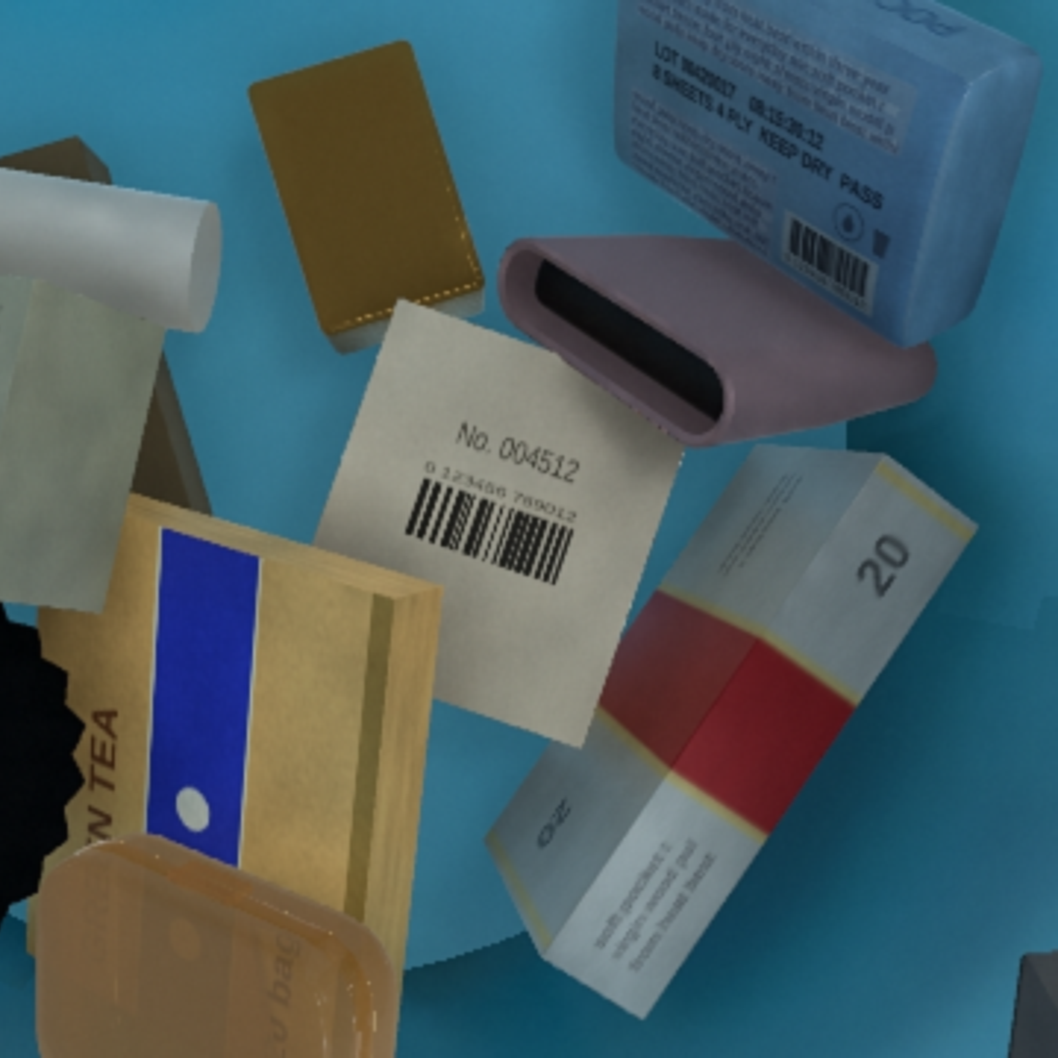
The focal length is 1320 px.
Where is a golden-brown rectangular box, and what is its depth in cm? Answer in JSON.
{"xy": [383, 186], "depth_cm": 22.8}
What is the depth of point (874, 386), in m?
0.210
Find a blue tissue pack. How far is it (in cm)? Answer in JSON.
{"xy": [880, 124], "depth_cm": 19.0}
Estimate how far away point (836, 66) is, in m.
0.193
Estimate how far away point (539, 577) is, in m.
0.212
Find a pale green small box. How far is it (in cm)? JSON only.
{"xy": [48, 427], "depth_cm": 19.5}
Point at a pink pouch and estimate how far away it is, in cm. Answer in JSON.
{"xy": [630, 301], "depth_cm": 19.9}
